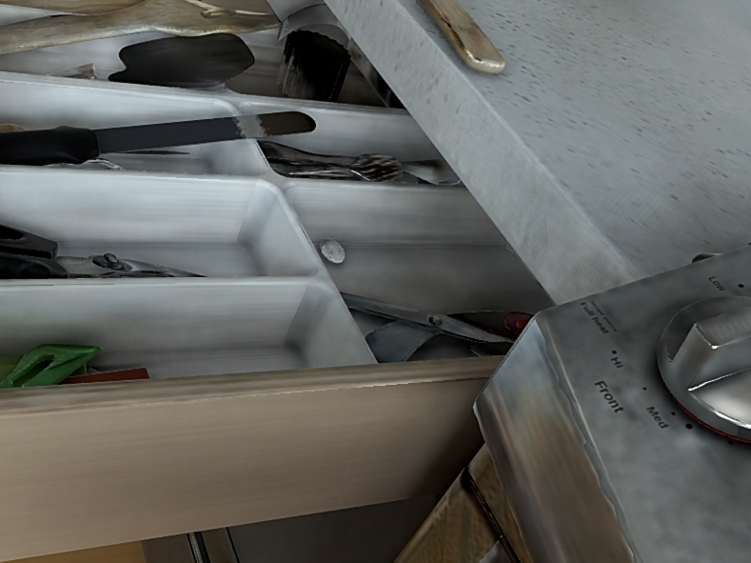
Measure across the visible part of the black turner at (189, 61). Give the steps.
Actual size ≈ 9.4 cm
Opposite edges: (125, 67), (253, 56)
Apparent size = √((253 − 125)² + (67 − 56)²) = 128 px
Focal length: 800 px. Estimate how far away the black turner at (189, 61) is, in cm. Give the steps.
Distance = focal length × actual size / apparent size = 800 × 9.4 / 128 = 58.8 cm
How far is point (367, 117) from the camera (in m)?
0.60
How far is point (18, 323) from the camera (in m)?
0.39
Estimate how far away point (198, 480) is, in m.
0.34
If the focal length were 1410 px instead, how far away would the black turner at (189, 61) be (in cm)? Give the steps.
Distance = focal length × actual size / apparent size = 1410 × 9.4 / 128 = 103.5 cm
